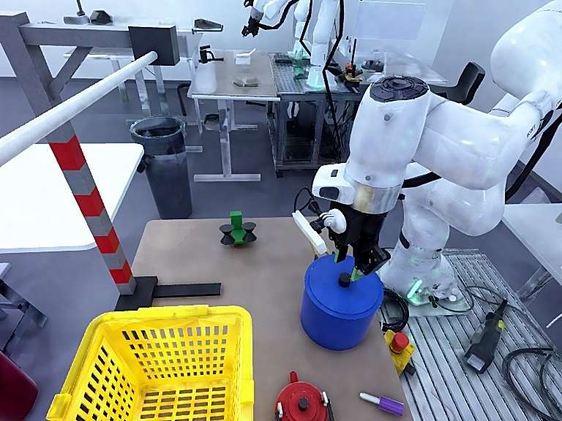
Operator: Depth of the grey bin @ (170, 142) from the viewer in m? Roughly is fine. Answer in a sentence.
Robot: Its depth is about 1.8 metres.
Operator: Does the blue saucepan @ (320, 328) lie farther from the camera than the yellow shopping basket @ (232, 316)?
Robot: Yes.
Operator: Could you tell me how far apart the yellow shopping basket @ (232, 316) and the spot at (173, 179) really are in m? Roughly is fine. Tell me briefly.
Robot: Best guess: 1.6 metres.
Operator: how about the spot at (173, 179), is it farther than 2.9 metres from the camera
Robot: No.
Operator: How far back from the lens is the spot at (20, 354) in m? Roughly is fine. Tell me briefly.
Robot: Close to 1.5 metres.
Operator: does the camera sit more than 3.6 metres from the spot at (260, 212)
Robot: No.
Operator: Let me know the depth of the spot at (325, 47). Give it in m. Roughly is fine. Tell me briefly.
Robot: 2.1 metres, roughly.
